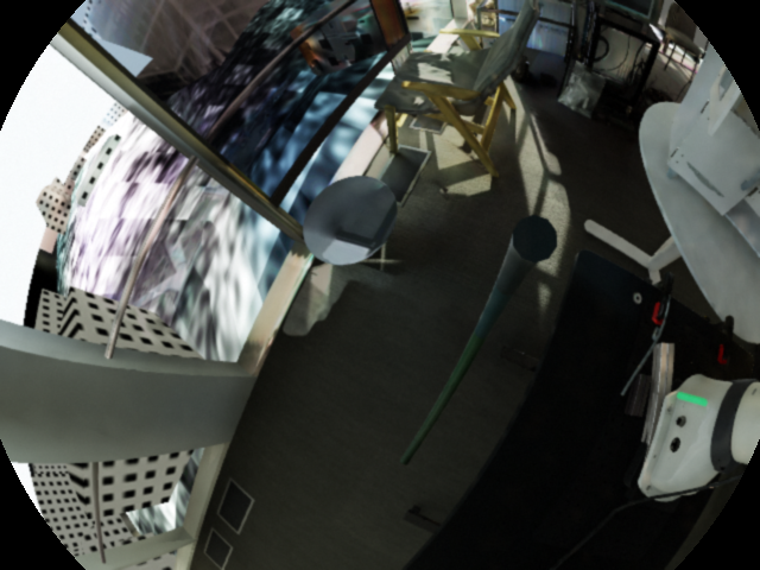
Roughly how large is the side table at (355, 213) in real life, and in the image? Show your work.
Actual span: about 44.0 cm
Opposite edges: (314, 255), (385, 184)
Span in pixels = sqrt((385 - 314)^2 + (255 - 184)^2) = 100 px
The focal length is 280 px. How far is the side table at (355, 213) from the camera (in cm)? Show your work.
Distance = focal length * actual span / span in pixels = 280 * 44.0 / 100 = 123.2 cm
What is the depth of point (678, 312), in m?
0.32
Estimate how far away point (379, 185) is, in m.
1.20
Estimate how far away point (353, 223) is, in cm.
118.3
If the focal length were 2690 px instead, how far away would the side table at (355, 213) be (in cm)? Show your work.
Distance = focal length * actual span / span in pixels = 2690 * 44.0 / 100 = 1183.6 cm
